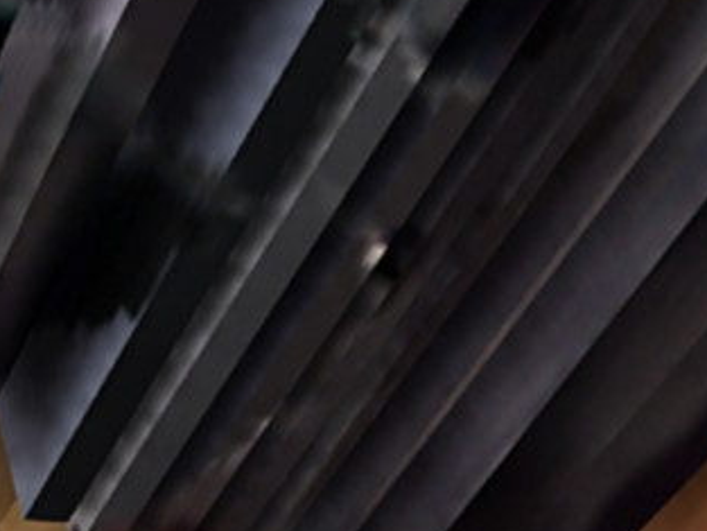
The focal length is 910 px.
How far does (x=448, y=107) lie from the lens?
0.063 m

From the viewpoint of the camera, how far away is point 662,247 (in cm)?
8.2

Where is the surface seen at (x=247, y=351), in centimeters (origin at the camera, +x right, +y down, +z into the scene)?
(-0.8, 0.7, 6.9)

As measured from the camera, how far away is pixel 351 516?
83 mm

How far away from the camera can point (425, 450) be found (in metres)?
0.087

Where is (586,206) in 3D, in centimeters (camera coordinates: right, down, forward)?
(1.9, -0.5, 7.7)

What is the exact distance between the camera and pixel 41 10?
6.8 cm

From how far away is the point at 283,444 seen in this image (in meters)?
0.073

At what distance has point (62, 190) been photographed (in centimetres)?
5.6

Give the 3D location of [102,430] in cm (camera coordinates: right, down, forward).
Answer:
(-1.8, 1.2, 6.5)

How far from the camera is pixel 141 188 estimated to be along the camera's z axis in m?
0.066

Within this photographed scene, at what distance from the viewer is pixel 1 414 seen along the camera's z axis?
0.073 m
